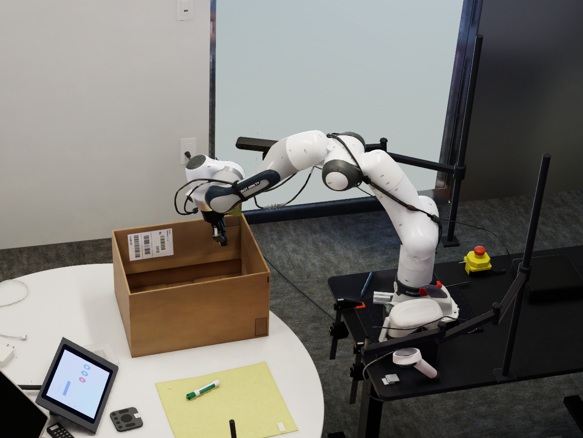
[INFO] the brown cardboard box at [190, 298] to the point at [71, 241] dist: 1.9 meters
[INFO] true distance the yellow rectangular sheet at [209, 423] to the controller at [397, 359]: 0.6 meters
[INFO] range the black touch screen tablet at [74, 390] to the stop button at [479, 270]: 1.4 meters
